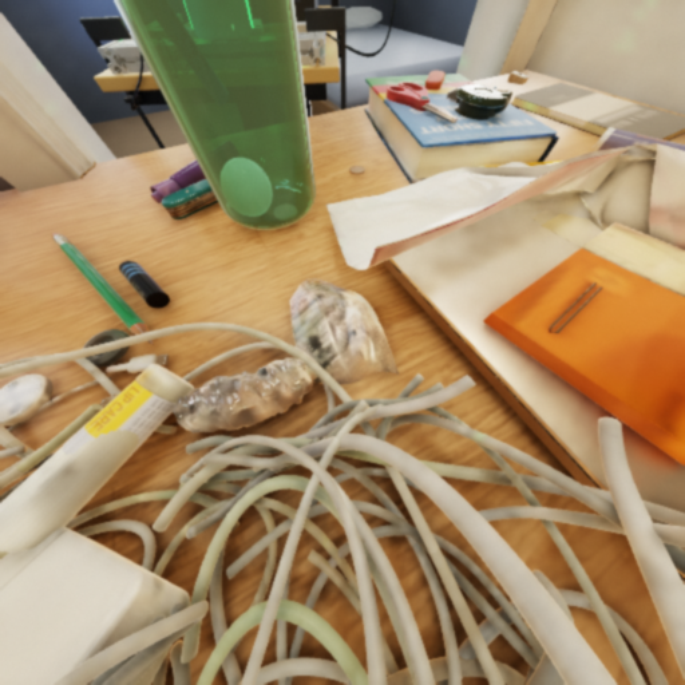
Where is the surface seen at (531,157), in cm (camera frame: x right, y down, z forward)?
(21.9, -21.5, 23.5)

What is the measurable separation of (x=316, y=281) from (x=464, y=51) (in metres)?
0.750

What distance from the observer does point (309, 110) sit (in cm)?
119.6

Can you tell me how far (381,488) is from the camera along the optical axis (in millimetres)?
104

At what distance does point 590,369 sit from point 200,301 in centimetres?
24.7

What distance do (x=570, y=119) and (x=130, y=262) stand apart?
1.915ft

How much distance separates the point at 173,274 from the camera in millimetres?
174

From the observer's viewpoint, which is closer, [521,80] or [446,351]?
[446,351]

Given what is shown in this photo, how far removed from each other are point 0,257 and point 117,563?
1.020ft

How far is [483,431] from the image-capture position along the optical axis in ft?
0.379

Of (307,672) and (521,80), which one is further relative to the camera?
(521,80)

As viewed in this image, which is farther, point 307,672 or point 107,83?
point 107,83

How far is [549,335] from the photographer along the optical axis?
0.109 m

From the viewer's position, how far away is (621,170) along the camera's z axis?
0.154 metres

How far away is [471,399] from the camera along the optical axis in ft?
0.406

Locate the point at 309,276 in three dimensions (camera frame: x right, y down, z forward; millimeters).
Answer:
(-28, -56, 172)

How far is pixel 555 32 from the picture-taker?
0.385m
